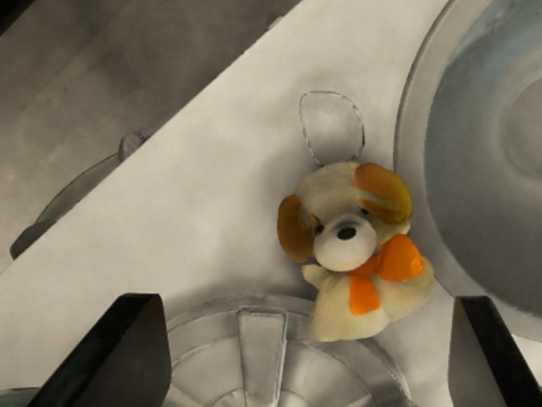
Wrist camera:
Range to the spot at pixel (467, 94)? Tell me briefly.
Somewhere near 8.7 in.
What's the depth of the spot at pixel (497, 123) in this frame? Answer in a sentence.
I'd estimate 9.2 in.
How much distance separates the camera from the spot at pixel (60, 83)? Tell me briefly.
25.8 in, roughly.
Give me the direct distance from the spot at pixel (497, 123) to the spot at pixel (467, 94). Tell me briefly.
~1.0 in
